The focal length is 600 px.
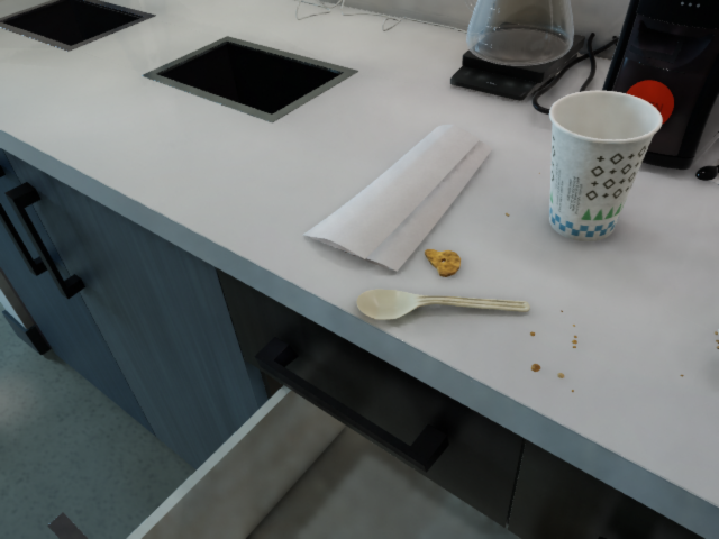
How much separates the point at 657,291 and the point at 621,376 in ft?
0.341

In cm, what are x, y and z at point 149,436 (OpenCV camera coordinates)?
(-50.5, 40.2, 144.9)

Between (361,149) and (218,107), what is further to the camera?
(218,107)

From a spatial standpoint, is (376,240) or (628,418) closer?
(628,418)

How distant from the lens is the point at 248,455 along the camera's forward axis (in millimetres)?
750

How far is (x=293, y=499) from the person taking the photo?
33.96 inches

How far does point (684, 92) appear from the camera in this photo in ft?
1.894

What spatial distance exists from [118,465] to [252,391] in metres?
0.766

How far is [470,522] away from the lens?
820 mm

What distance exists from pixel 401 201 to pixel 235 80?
58.0 cm

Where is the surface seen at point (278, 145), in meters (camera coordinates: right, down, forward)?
(-0.099, -0.151, 0.733)

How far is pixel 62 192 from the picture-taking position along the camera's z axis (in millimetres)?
840

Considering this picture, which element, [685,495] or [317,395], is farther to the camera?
[317,395]

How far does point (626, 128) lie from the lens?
0.540m

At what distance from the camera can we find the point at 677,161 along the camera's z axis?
24.48 inches

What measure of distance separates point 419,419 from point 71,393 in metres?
1.290

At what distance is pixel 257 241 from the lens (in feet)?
1.954
